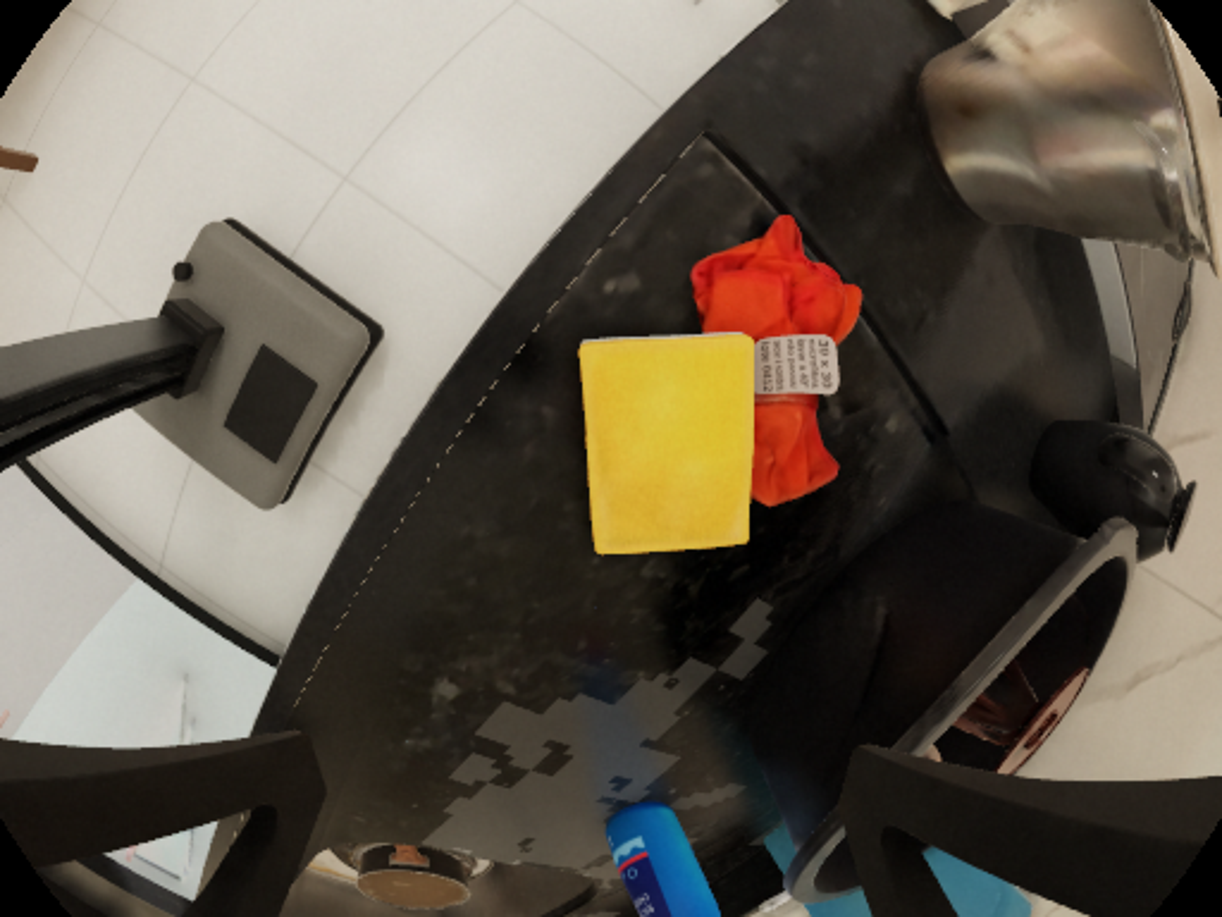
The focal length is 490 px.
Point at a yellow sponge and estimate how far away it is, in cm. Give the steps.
Location: (657, 481)
Edges: (587, 447), (753, 439)
Span in pixels = √((753 - 587)² + (447 - 439)²) = 166 px
Real span ≈ 7.7 cm
Depth = focal length × real span / span in pixels = 490 × 7.7 / 166 = 22.7 cm
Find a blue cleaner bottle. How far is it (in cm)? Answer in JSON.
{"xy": [647, 841], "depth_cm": 31.7}
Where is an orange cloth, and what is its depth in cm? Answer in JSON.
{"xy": [810, 311], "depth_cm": 21.5}
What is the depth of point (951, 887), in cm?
27.6
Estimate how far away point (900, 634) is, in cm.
23.7
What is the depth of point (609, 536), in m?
0.237
